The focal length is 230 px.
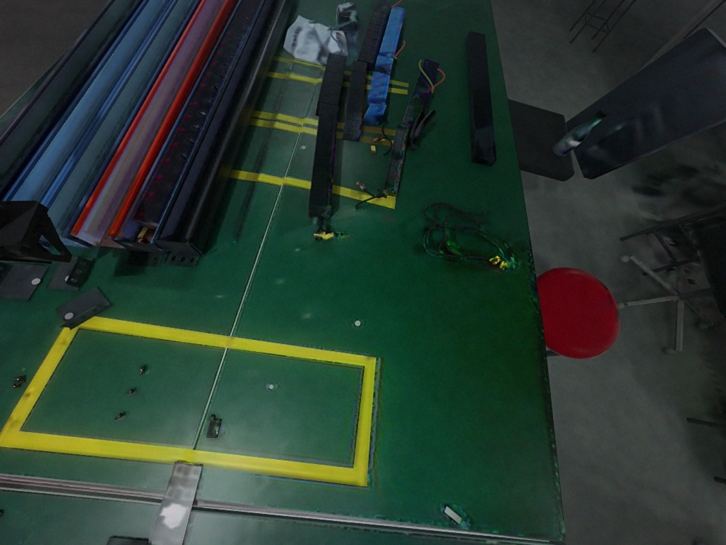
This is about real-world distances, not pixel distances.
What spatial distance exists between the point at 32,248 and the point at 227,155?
12.97 inches

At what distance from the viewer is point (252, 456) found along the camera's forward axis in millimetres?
367

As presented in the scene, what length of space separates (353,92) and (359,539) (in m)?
0.961

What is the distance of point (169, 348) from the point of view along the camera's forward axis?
15.78 inches

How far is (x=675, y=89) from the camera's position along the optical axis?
0.867 metres

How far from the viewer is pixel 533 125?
1.094 meters

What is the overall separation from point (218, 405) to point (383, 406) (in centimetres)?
27.9

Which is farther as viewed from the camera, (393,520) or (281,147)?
(281,147)

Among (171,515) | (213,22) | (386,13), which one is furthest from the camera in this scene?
(386,13)

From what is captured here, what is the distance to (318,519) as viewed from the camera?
35.8 cm

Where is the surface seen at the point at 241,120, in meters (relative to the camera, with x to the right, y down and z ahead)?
(-0.284, -0.354, 0.538)

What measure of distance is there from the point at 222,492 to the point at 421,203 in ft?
2.174

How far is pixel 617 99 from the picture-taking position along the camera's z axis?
1.031 metres

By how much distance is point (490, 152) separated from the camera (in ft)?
2.095

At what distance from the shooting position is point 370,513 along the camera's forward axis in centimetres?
36.4

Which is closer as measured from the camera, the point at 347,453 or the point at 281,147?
the point at 347,453

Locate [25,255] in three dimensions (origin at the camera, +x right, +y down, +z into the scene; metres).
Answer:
(-0.445, -0.022, 0.304)
